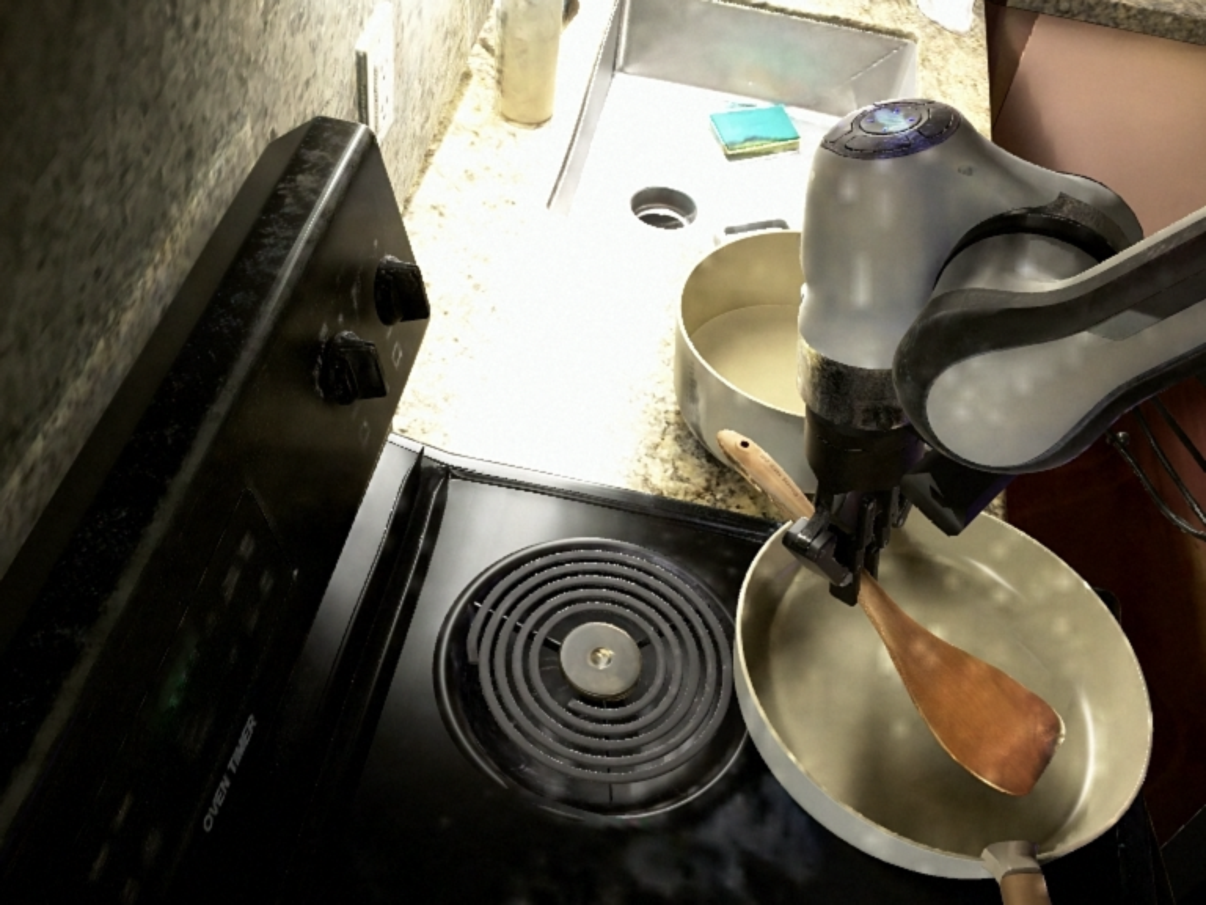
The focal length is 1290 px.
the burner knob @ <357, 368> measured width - 3.2 cm
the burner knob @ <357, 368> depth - 75.7 cm
